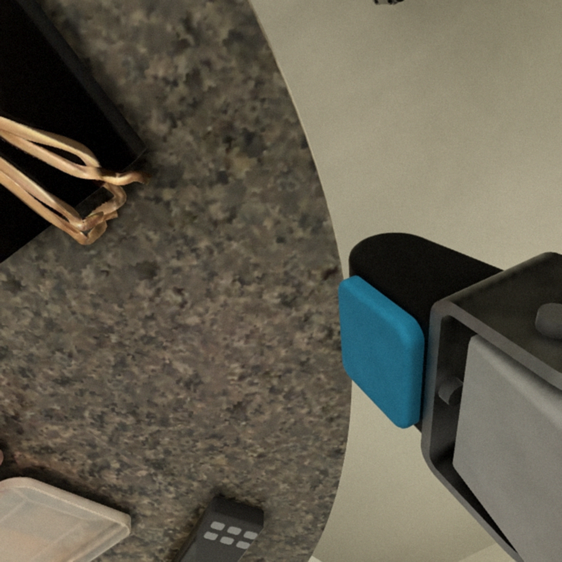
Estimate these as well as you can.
Out of the surface at [443, 241] and the black remote control at [227, 536], closest to the camera is the black remote control at [227, 536].
The camera sees the surface at [62, 25] at a depth of 19.3 cm.
The surface at [521, 20] has a depth from the camera of 84.8 cm.
Of the surface at [250, 483] and the surface at [149, 88], the more distant from the viewpoint is the surface at [250, 483].
The distance from the surface at [250, 483] to the black remote control at [227, 536] is 4.4 cm.
The surface at [47, 124] has a depth from the camera of 19.5 cm.
